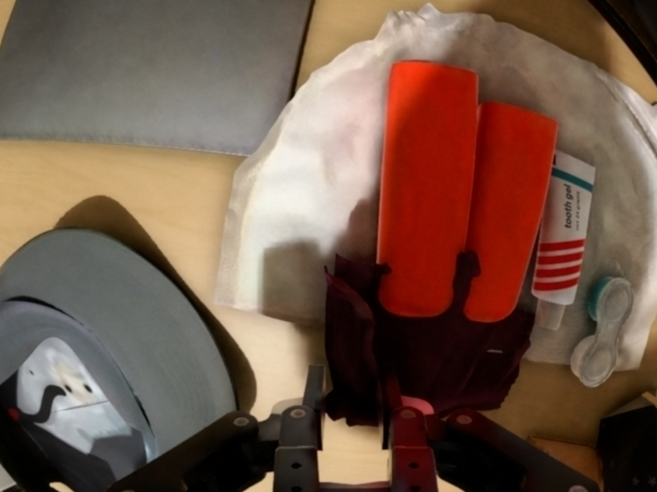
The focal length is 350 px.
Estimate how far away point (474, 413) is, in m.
0.107
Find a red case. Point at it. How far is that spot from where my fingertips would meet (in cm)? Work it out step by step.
Where the fingertips would meet: pixel (351, 381), depth ≈ 15.6 cm
Red case: pixel (419, 220), depth ≈ 14.4 cm
Ahead = object depth - fingertip depth = 14.4 - 15.6 = -1.2 cm
Right of the fingertips ≈ 2.8 cm
Down from the fingertips ≈ -7.4 cm
Total distance = √(ahead² + right² + down²) = √((-1.2)² + 2.8² + (-7.4)²) = 8.0 cm
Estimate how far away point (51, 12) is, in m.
0.138
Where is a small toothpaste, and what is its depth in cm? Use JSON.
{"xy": [570, 178], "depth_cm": 15.5}
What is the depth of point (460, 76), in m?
0.134
